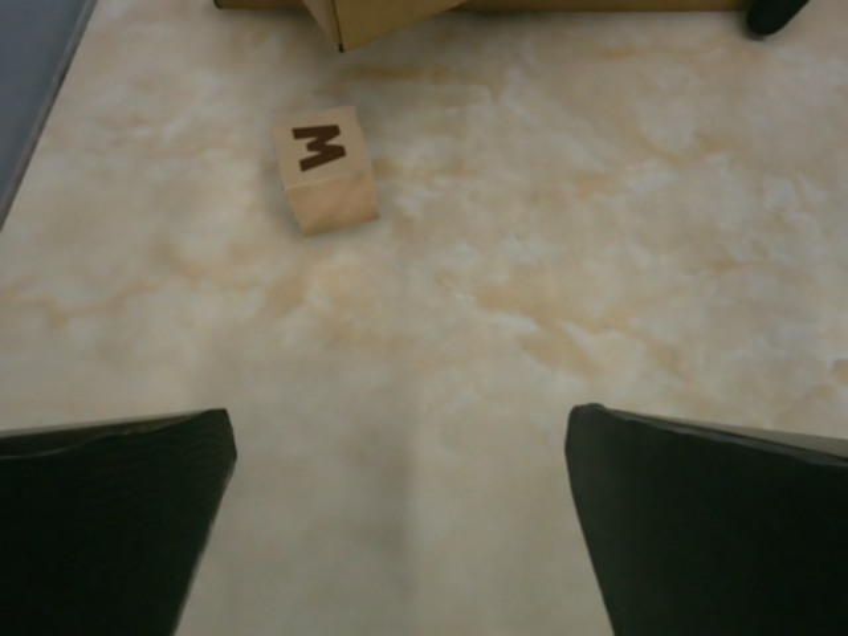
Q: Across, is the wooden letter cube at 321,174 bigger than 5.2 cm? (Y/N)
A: N
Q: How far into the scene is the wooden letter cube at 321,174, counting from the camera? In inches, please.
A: Depth: 6.5 in.
